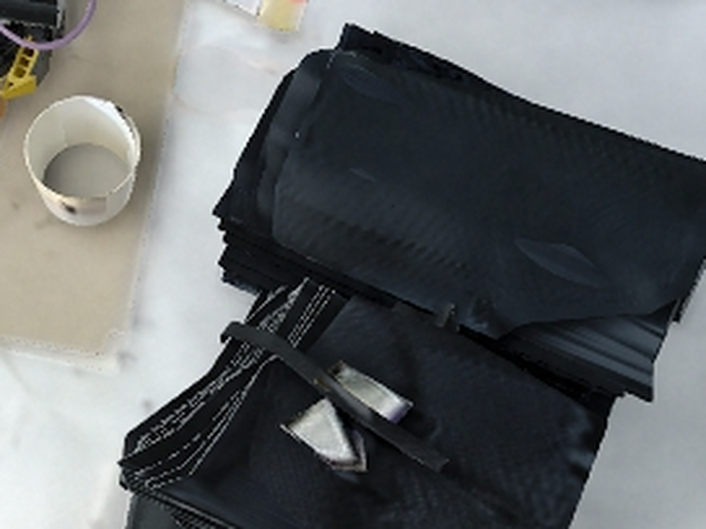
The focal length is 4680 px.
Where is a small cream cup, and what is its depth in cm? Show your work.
Position in the image: (84, 190)
Edges: (83, 96), (83, 225)
Size in pixels = 225 - 96 = 129 px
Physical size ~ 12.7 cm
Distance from the camera = focal length * physical size / size in pixels = 4680 * 12.7 / 129 = 460.7 cm
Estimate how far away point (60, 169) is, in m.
4.659
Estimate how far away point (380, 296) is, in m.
4.479
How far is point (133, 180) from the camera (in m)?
4.600
